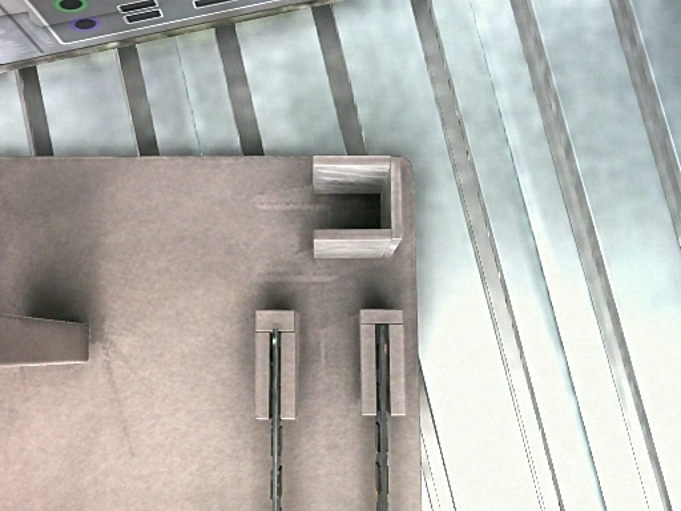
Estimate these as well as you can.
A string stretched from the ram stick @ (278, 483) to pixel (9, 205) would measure 14.5 cm.
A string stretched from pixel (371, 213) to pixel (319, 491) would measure 10.5 cm.
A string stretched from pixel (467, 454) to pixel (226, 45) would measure 19.1 cm.
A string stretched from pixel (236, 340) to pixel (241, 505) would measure 6.0 cm.
